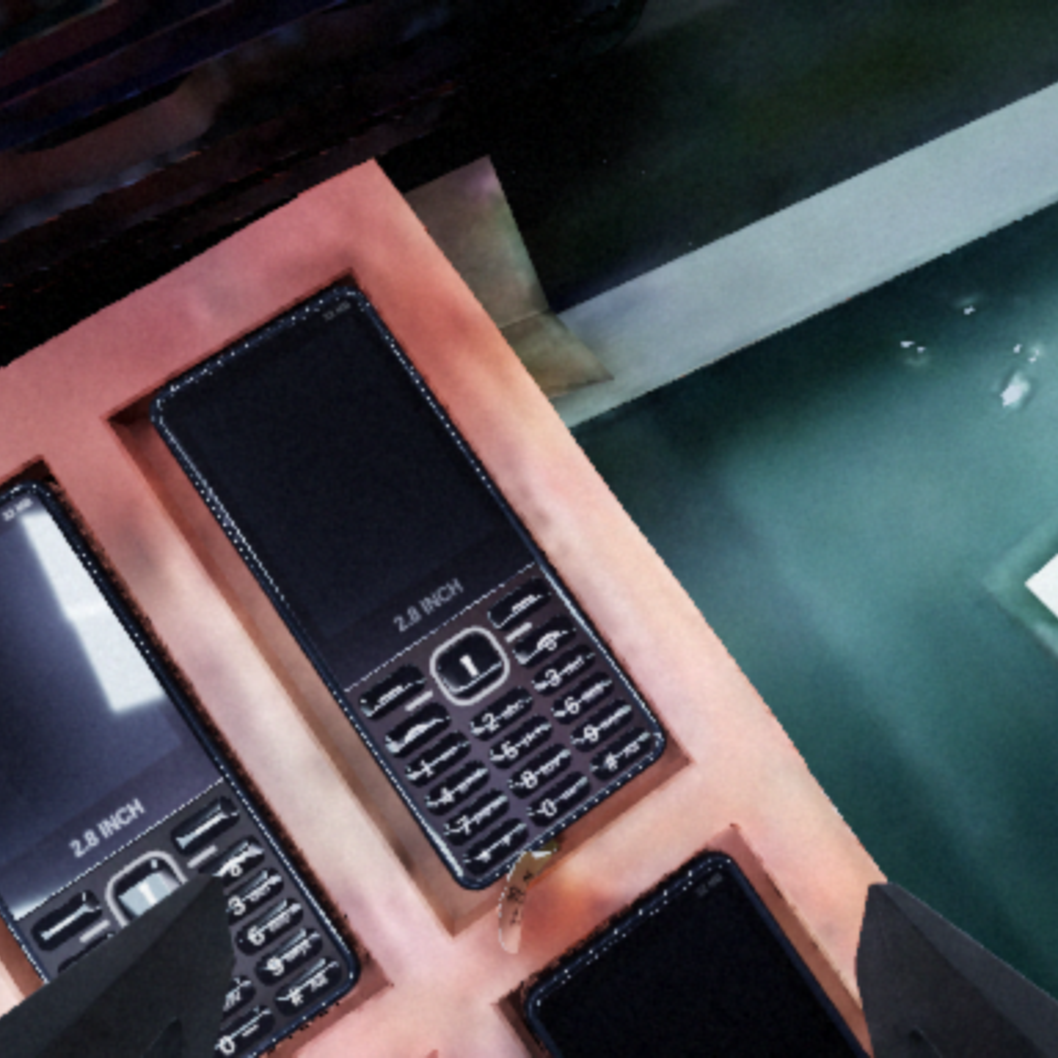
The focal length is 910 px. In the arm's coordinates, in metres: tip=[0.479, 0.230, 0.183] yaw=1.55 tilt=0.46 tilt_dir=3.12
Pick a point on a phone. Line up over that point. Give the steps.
Phone: pixel (348, 508)
Going straight down, the gripper lands at: (541, 773)
Offset right in the image ≈ -0.042 m
Offset up in the image ≈ 0.056 m
Image right, in the arm's axes = (cos(yaw), sin(yaw)) = (cos(1.55), sin(1.55)) = (0.021, 1.000)
Image up, in the arm's axes = (-sin(yaw), cos(yaw)) = (-1.000, 0.021)
Move = offset right * image right + offset up * image up = -0.042 * (0.021, 1.000) + 0.056 * (-1.000, 0.021) = (-0.057, -0.041) m
New position = tip + move = (0.479, 0.230) + (-0.057, -0.041) = (0.422, 0.189) m
Distance to move = sqrt((-0.057)^2 + (-0.041)^2) = 0.070 m
Lined up to begin with (within 0.02 m)? 0.070 >= 0.02, so no
